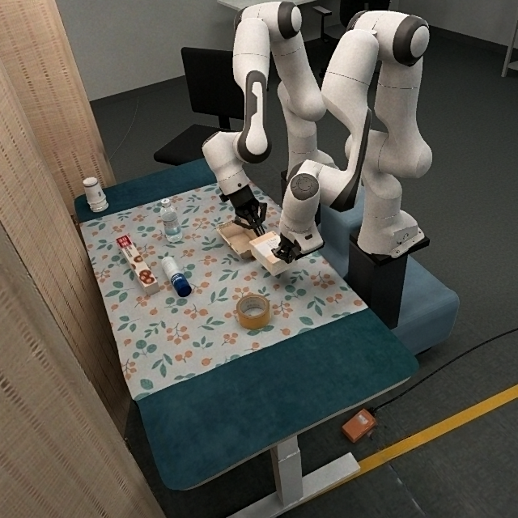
- the yellow tape roll physical width (feet): 0.3
- farther object (the clear water bottle @ (170, 214) | the yellow tape roll): clear water bottle
